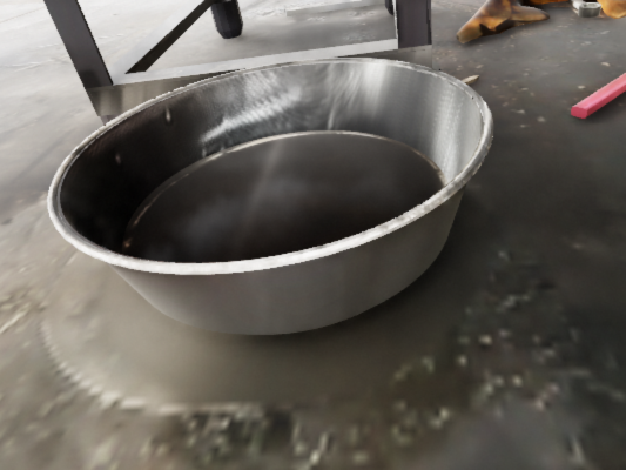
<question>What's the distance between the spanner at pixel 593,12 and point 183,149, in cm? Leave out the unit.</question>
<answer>47.4</answer>
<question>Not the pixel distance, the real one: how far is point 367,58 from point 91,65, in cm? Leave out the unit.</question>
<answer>20.7</answer>
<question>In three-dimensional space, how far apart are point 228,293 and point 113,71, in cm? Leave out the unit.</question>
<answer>29.2</answer>
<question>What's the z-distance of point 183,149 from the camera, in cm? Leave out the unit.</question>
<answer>35.1</answer>
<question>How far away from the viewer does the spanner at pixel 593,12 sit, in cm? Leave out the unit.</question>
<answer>52.8</answer>
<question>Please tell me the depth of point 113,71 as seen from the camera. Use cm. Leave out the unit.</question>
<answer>41.0</answer>
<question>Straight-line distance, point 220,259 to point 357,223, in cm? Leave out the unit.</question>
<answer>7.6</answer>
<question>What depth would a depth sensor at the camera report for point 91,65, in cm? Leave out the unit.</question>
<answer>37.2</answer>
